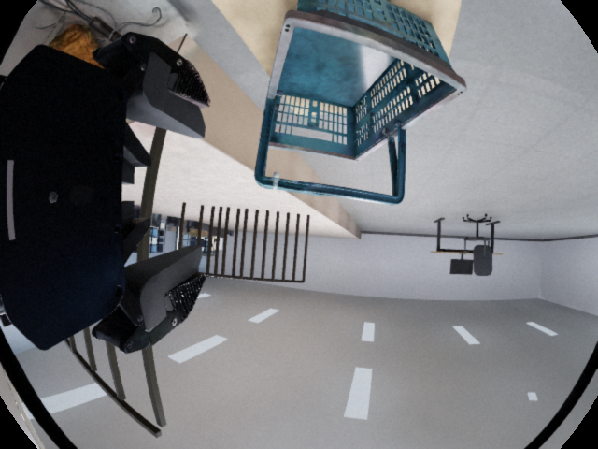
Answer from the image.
| the blue basket seen at (341, 69) observed depth | 34.4 centimetres |
| depth gap pixel (491, 50) vs pixel (116, 343) | 40.9 centimetres |
| lens-to-pixel (429, 68) distance | 17.1 centimetres |
| deeper object, pixel (538, 125) vs pixel (444, 15) | pixel (538, 125) |
| viewer distance to pixel (225, 39) | 67.2 centimetres |
| Euclidean distance the blue basket seen at (341, 69) to pixel (116, 343) | 44.6 centimetres |
| lens-to-pixel (205, 141) distance | 82.6 centimetres |
| pixel (429, 68) distance from pixel (491, 50) | 81.2 centimetres |
